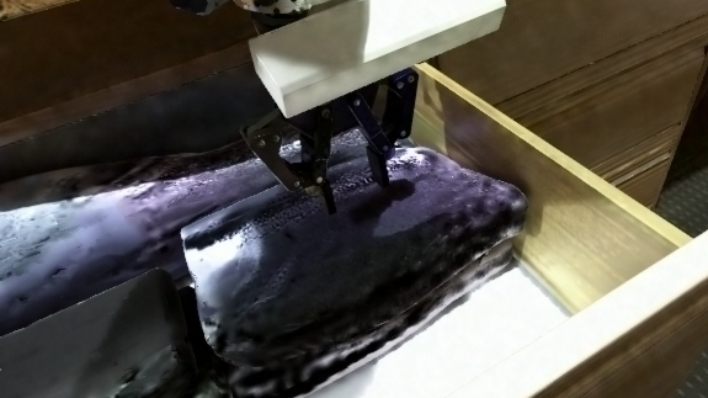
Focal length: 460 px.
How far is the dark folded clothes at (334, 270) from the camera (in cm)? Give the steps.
Physical size: about 28.7 cm
Opposite edges: (203, 330), (517, 187)
Apparent size = sqrt((517 - 203)^2 + (330 - 187)^2) = 345 px
Depth = focal length * physical size / apparent size = 460 * 28.7 / 345 = 38.3 cm
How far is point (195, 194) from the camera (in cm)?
46.1
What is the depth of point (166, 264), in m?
0.465
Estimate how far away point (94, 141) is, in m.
0.504
